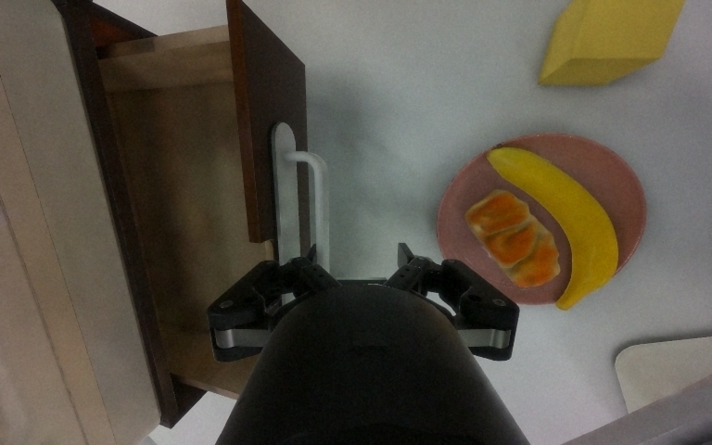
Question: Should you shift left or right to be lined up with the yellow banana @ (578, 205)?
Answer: Right

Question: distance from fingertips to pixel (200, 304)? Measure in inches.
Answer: 9 inches

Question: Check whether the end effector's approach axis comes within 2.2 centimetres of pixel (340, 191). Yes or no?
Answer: No

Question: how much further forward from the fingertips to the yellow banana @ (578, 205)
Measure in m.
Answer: 0.03 metres

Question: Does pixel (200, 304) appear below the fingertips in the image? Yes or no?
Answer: Yes

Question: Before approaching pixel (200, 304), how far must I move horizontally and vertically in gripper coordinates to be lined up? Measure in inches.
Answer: Left: 8 inches / down: 4 inches

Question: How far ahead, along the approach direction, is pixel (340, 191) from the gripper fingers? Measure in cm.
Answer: 14 centimetres

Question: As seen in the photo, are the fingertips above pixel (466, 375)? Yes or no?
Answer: Yes

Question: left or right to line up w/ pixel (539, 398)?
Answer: Right

